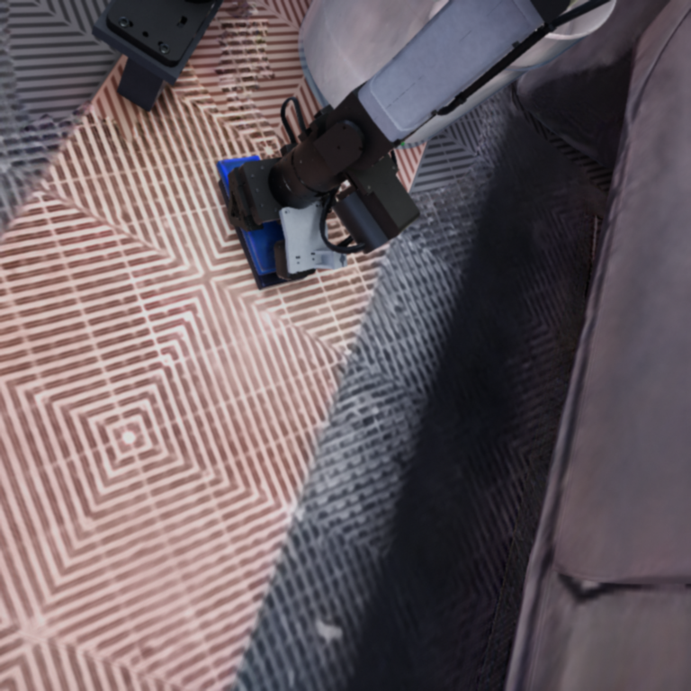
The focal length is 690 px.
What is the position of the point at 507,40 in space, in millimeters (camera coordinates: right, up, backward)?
(109, 205, -467)

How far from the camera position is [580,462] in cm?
59.5

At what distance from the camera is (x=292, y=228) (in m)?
0.73

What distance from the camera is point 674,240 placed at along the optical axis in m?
0.62

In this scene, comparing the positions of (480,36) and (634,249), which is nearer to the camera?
(480,36)

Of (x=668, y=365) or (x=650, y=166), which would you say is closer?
(x=668, y=365)

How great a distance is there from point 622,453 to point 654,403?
0.05 metres

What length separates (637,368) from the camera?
58.0cm

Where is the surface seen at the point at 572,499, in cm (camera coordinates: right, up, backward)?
(19.1, -12.9, -58.2)

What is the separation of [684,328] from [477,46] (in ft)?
0.90

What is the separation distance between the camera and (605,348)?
0.64 m

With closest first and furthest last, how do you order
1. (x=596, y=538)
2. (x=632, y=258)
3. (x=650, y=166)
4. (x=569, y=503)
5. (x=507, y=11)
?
(x=507, y=11), (x=596, y=538), (x=569, y=503), (x=632, y=258), (x=650, y=166)

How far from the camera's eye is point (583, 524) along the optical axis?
55.5 cm

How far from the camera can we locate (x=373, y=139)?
58.7cm

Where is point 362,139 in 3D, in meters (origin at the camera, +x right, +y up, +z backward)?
(0.014, 0.175, -0.590)

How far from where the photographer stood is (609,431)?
22.68 inches

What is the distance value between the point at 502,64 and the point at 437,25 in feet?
0.18

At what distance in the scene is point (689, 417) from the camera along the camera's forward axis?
50.9 centimetres

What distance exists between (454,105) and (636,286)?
239 mm

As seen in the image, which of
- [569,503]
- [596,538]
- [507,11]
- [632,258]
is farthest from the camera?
[632,258]

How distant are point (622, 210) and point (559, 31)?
296 mm

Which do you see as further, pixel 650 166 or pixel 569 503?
pixel 650 166

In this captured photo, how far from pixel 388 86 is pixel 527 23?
132 millimetres
